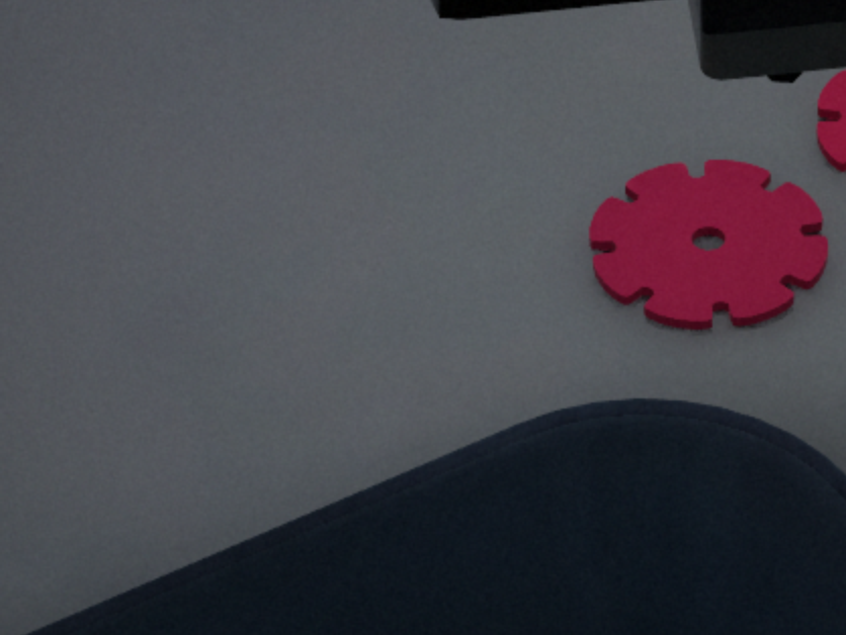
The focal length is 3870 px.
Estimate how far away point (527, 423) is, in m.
0.462
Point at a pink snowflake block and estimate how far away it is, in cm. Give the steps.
Location: (646, 245)
Edge pixels: (613, 251), (825, 236)
Span in pixels = √((825 - 613)² + (251 - 236)²) = 213 px
Real span ≈ 3.0 cm
Depth = focal length × real span / span in pixels = 3870 × 3.0 / 213 = 54.5 cm
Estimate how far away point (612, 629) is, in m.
0.477
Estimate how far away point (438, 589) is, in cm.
46.4
